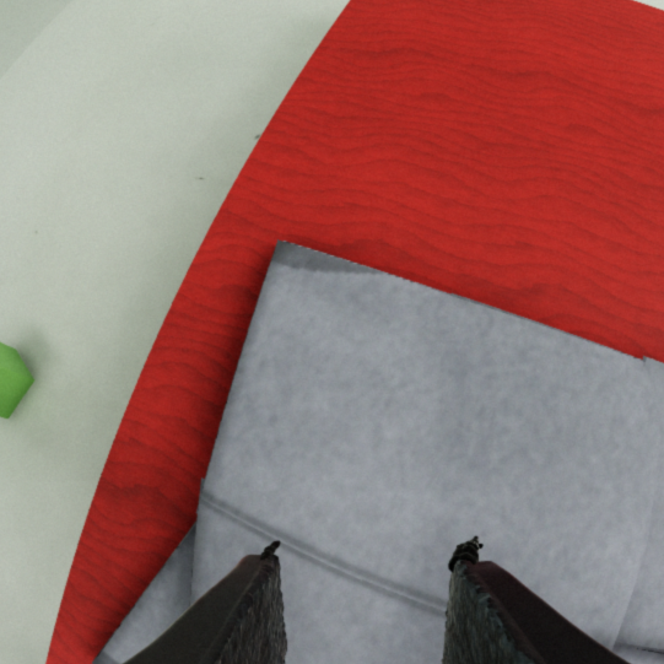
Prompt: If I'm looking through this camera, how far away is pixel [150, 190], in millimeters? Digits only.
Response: 302

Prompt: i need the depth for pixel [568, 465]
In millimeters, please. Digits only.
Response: 119

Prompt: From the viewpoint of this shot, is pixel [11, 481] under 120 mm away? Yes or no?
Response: no

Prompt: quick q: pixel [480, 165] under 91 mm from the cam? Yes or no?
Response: no

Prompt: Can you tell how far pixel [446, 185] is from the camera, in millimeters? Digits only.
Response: 169

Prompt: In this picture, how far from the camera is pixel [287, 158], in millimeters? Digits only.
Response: 187

